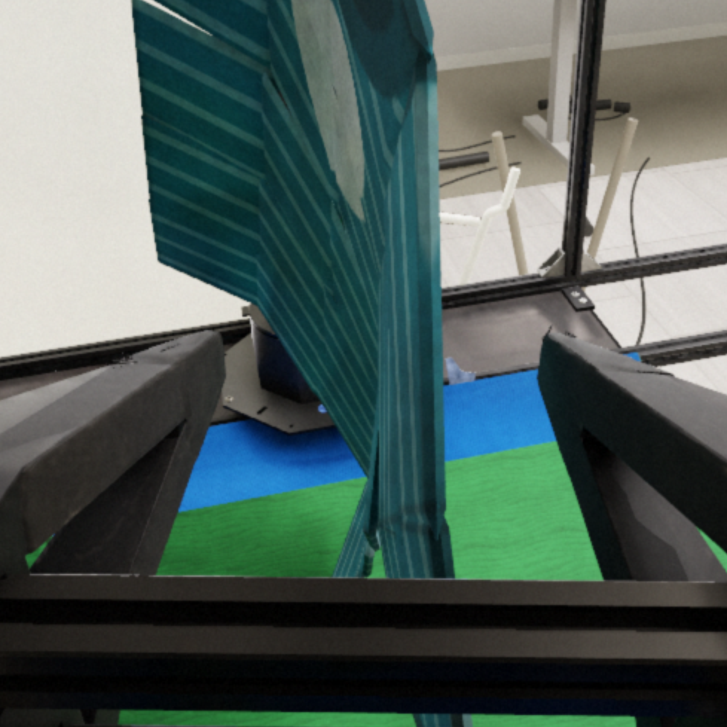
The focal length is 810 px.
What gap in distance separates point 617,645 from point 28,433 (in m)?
0.072

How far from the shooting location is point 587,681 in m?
0.082

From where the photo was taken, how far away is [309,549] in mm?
573

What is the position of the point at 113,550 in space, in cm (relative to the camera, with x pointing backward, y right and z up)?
(-12.7, -3.9, -2.9)

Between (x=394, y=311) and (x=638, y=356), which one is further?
(x=638, y=356)

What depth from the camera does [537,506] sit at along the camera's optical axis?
589 millimetres

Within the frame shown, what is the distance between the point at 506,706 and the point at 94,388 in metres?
0.072

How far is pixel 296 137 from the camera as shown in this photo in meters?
0.392

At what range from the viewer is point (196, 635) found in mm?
82

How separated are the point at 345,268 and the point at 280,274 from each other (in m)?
0.133

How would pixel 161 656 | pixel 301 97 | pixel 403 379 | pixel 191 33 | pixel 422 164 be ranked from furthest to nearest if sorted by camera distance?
pixel 191 33 > pixel 301 97 > pixel 403 379 > pixel 422 164 > pixel 161 656

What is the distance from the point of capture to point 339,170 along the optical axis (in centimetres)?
33.6

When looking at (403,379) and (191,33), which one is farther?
(191,33)

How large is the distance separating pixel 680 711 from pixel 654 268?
99.9 centimetres

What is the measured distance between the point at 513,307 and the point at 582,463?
856 millimetres

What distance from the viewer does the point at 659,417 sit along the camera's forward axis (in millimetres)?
109

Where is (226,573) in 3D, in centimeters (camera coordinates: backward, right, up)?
(-56.2, -9.4, -14.4)

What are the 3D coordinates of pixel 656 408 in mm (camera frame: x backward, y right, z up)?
(-111, 40, -6)

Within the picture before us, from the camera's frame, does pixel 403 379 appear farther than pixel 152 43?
No

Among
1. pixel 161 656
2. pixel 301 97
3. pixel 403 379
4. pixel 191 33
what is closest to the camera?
pixel 161 656

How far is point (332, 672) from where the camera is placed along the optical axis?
0.082m

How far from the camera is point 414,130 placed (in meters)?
0.154
